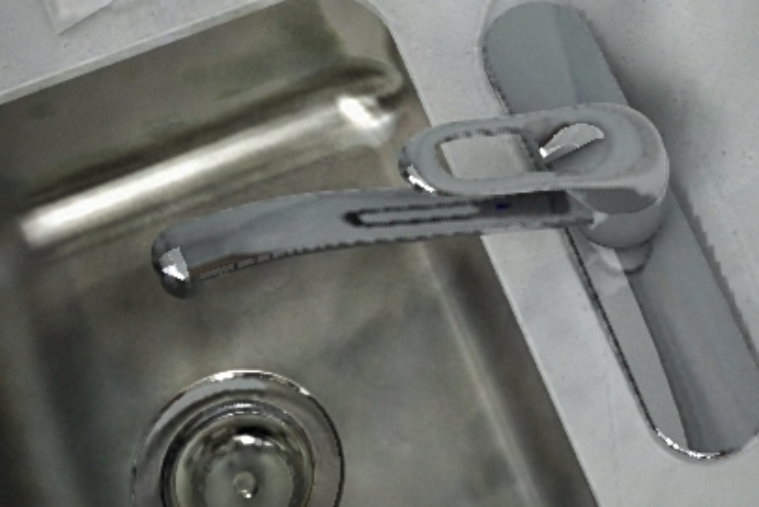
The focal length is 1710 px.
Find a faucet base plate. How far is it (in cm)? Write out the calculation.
Pixel: (694, 380)
Opposite edges: (633, 246), (730, 457)
Size in pixels = √((730 − 633)² + (457 − 246)²) = 232 px
Physical size ≈ 10.7 cm
Distance from the camera = focal length × physical size ÷ size in pixels = 1710 × 10.7 ÷ 232 = 78.9 cm
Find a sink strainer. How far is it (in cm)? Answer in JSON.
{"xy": [253, 449], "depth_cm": 97.1}
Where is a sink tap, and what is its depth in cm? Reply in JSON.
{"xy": [305, 229], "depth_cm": 69.2}
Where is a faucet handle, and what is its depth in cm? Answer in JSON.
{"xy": [606, 171], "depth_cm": 73.1}
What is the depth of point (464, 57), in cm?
88.0
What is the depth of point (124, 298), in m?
0.984
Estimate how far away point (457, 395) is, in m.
0.950
